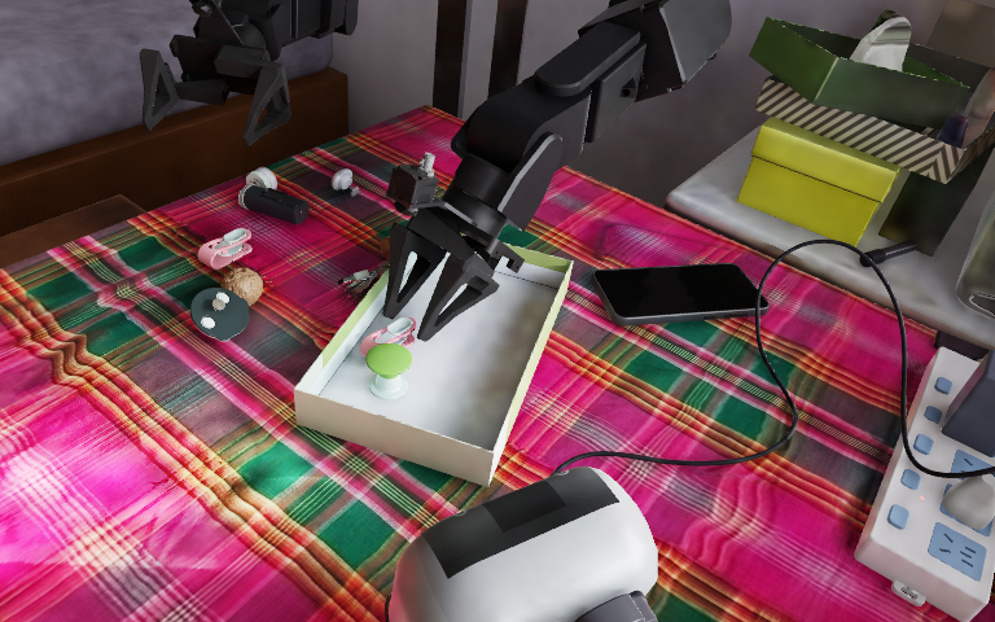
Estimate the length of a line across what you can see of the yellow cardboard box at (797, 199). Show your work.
Actual span ≈ 14.6 cm
Endpoints: (743, 181), (869, 224)
Apparent span = √((869 - 743)² + (224 - 181)²) = 133 px
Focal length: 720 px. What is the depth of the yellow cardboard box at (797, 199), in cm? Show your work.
Distance from the camera = focal length · actual span / apparent span = 720 · 14.6 / 133 = 79.0 cm
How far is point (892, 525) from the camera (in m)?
0.49
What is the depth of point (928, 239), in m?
0.83
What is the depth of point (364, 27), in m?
2.09
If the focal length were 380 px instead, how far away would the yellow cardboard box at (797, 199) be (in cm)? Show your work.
Distance from the camera = focal length · actual span / apparent span = 380 · 14.6 / 133 = 41.7 cm
